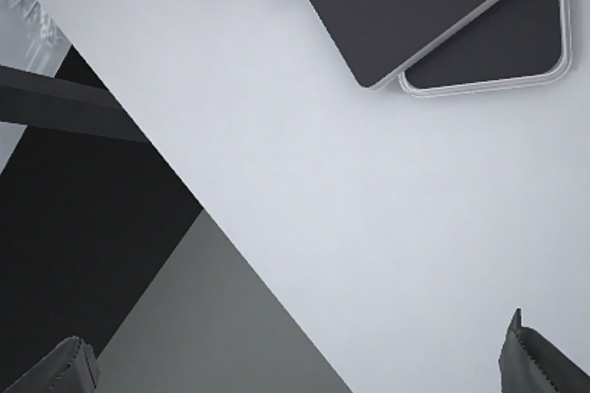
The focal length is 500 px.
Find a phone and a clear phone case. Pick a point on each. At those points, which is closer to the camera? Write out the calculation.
Phone: pixel (466, 56), depth ≈ 23.5 cm
Clear phone case: pixel (566, 60), depth ≈ 21.3 cm
Compare the depths: 21.3 < 23.5
Answer: clear phone case
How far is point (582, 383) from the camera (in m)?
0.075
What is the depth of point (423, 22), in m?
0.238
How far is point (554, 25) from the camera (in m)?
0.217
